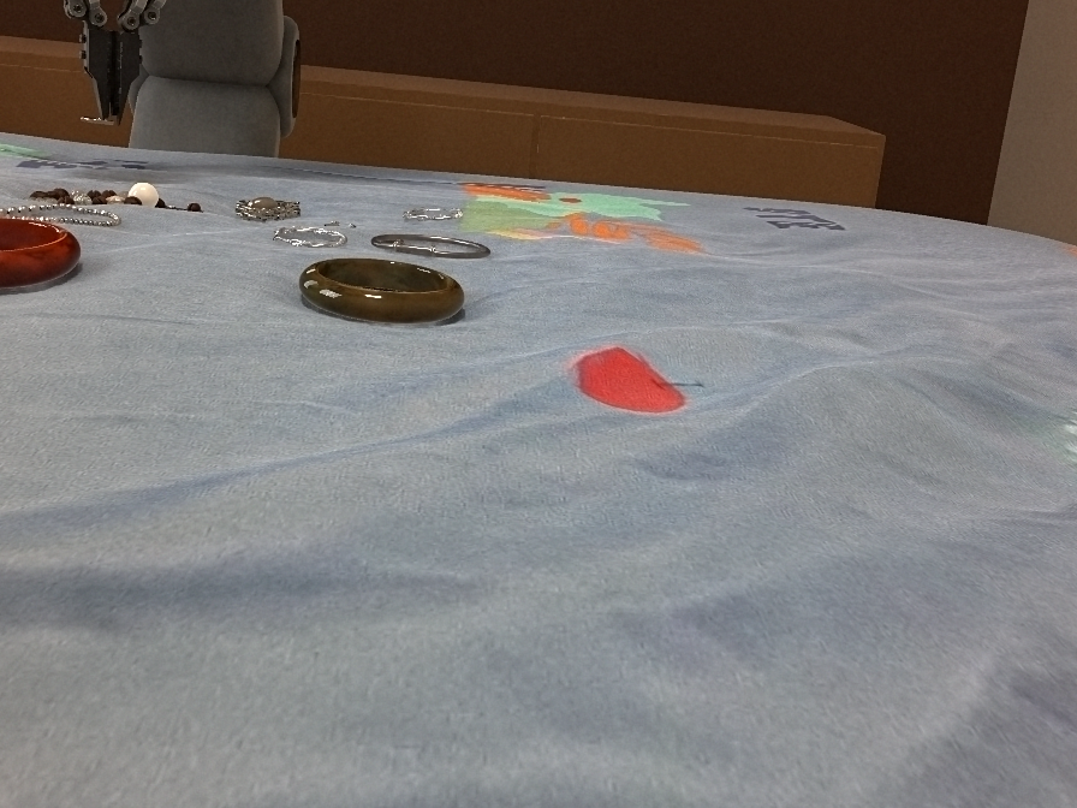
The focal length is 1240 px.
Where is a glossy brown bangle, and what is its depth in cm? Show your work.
Pixel: (424, 289)
Edges: (299, 281), (463, 300)
Span in pixels = √((463 − 299)² + (300 − 281)²) = 165 px
Physical span ≈ 7.5 cm
Distance = focal length × physical span / span in pixels = 1240 × 7.5 / 165 = 56.4 cm
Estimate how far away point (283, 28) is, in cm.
152.4
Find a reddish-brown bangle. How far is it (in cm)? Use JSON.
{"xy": [37, 244], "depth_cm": 59.9}
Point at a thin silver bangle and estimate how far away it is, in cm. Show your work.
Pixel: (404, 249)
Edges: (370, 240), (490, 251)
Span in pixels = √((490 − 370)² + (251 − 240)²) = 121 px
Physical span ≈ 6.9 cm
Distance = focal length × physical span / span in pixels = 1240 × 6.9 / 121 = 70.7 cm
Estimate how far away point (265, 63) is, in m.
1.484
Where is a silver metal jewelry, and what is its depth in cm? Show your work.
Pixel: (255, 206)
Edges: (235, 209), (300, 209)
Span in pixels = 300 − 235 = 65 px
Physical span ≈ 4.2 cm
Distance = focal length × physical span / span in pixels = 1240 × 4.2 / 65 = 80.1 cm
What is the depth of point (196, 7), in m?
1.370
